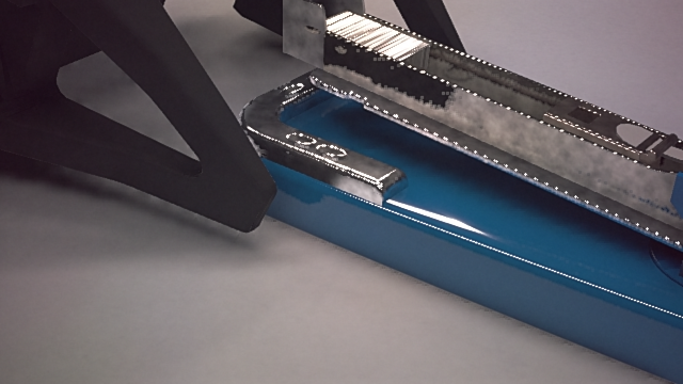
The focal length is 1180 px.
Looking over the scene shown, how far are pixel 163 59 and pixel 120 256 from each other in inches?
1.68

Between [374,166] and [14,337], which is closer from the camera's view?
[14,337]

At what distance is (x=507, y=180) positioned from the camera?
0.248 m

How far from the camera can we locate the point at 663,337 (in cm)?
20.9

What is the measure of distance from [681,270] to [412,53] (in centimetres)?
7.4

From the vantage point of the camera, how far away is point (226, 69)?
0.326 meters

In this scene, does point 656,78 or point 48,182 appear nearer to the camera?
point 48,182

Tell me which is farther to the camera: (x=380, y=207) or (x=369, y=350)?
(x=380, y=207)

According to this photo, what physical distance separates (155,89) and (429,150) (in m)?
0.062

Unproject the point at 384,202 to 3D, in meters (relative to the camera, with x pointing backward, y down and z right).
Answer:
(-0.239, 0.002, 0.009)

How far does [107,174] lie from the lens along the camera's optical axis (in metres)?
0.255

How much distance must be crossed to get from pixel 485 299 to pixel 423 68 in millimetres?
59

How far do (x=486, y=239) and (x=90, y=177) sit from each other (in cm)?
9.7

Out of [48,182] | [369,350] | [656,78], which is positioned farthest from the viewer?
[656,78]

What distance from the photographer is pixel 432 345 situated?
220mm

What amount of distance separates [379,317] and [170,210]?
0.195ft

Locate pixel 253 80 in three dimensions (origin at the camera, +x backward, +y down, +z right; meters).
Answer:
(-0.320, -0.030, -0.024)

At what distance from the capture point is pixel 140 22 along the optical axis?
23.0 cm

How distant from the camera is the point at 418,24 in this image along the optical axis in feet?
0.973

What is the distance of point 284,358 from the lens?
21.5 cm

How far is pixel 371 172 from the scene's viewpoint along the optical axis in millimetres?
242

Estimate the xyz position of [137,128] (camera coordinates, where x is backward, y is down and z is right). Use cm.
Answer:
(-29.4, -1.6, -5.1)

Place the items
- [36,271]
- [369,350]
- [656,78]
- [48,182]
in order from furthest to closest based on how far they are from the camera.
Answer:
1. [656,78]
2. [48,182]
3. [36,271]
4. [369,350]
